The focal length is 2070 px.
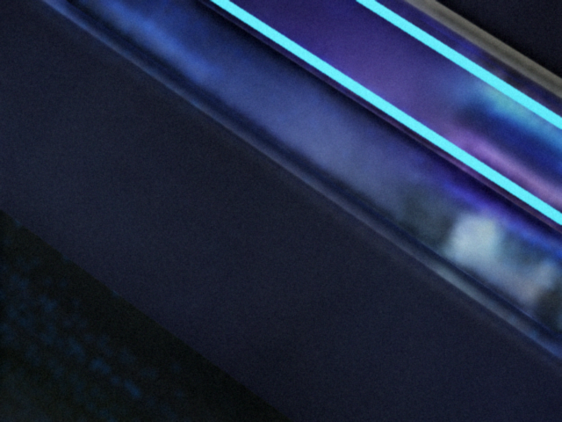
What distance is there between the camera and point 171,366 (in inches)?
20.45

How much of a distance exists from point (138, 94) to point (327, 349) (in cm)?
8.5

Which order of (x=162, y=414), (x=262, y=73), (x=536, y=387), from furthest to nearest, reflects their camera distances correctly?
(x=262, y=73), (x=536, y=387), (x=162, y=414)

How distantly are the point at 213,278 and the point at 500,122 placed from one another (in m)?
0.09

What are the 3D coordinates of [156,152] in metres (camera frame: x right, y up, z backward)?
(-0.033, 0.016, -0.551)

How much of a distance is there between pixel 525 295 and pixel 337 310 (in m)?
0.05

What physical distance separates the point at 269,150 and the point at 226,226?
0.079 ft

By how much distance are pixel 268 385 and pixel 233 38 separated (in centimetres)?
9.5

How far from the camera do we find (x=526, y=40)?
0.56 meters

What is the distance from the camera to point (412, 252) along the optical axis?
537 mm

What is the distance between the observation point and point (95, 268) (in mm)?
558

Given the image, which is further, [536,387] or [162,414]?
[536,387]

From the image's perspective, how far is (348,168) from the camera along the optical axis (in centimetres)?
55.4

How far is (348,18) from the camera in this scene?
0.54 m

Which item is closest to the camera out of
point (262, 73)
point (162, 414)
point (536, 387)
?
point (162, 414)

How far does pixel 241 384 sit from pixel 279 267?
0.03m

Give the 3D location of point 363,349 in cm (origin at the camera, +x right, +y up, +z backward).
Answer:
(2.1, -3.6, -53.4)

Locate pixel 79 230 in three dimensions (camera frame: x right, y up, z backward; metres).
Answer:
(-0.054, -0.005, -0.559)

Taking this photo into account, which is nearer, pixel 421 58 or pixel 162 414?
pixel 162 414

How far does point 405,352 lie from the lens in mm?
531

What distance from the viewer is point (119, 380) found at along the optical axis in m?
0.49

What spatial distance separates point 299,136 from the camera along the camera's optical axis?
558 mm
